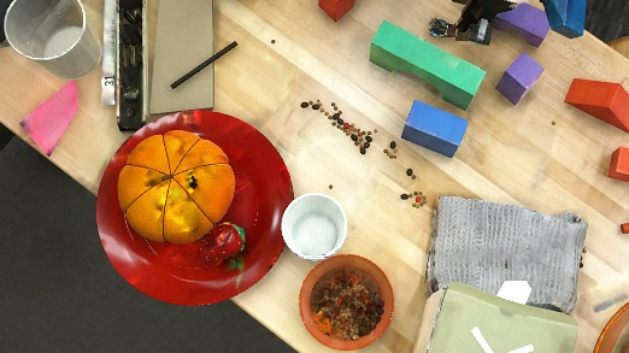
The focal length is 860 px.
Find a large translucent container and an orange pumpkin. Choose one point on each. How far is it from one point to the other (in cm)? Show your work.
Large translucent container: at (53, 33), depth: about 117.9 cm
Orange pumpkin: at (169, 184), depth: about 102.9 cm
Gap across the image: about 28.0 cm
Depth gap = 117.9 - 102.9 = 15.0 cm
Total distance = sqrt(gap across the image^2 + depth gap^2) = sqrt(28.0^2 + 15.0^2) = 31.8 cm
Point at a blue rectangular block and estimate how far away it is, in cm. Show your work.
Pixel: (434, 121)
Edge pixels: (407, 118), (461, 140)
Size in pixels = sqrt((461 - 407)^2 + (140 - 118)^2) = 58 px
Real size: about 7.4 cm
Distance = focal length * real size / size in pixels = 860 * 7.4 / 58 = 109.7 cm
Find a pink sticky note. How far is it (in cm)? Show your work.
Pixel: (39, 127)
Edge pixels: (33, 140), (78, 100)
Size in pixels = sqrt((78 - 33)^2 + (140 - 100)^2) = 60 px
Real size: about 7.7 cm
Distance = focal length * real size / size in pixels = 860 * 7.7 / 60 = 110.4 cm
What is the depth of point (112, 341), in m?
2.063
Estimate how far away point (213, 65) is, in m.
1.177
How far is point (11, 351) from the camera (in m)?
2.057
